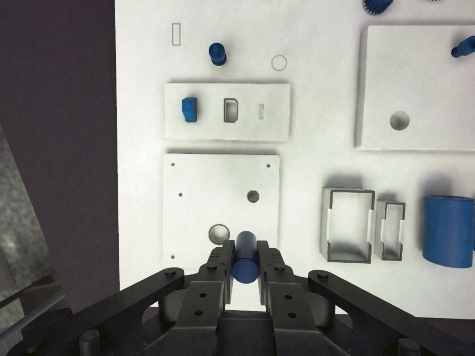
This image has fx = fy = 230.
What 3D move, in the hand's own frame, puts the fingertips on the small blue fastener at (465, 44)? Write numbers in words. one hundred seventy-five millimetres to the right; one hundred fifty-five millimetres up; fifty-six millimetres forward
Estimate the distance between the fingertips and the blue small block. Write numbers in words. one hundred twenty-nine millimetres
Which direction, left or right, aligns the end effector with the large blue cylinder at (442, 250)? right
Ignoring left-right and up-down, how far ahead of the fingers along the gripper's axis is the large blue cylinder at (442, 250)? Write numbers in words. fifty-four millimetres
